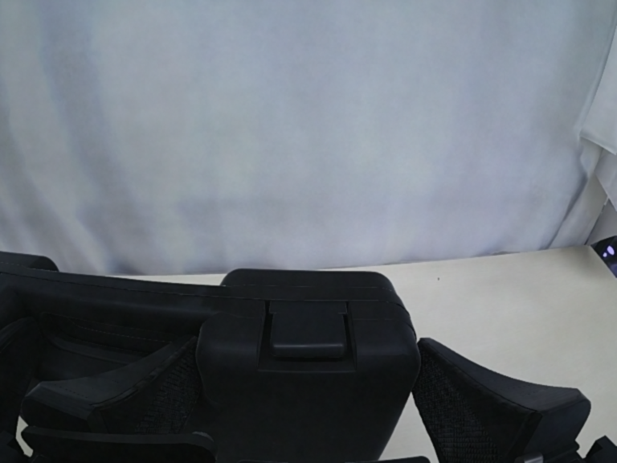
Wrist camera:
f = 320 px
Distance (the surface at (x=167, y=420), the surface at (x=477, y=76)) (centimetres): 38.1
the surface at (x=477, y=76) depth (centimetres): 28.6
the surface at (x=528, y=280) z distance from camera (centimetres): 42.7
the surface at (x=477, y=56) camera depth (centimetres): 27.1
